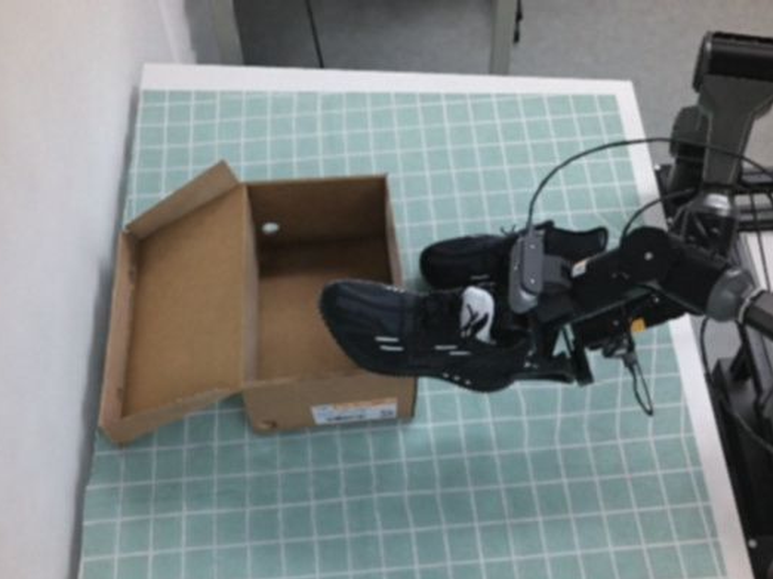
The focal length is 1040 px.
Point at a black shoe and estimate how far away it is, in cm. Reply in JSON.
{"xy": [391, 330], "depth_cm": 117.0}
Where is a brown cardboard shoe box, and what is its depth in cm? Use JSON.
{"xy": [193, 288], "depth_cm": 140.6}
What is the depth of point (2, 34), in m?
1.158
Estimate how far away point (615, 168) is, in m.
1.574
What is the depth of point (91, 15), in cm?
152.3
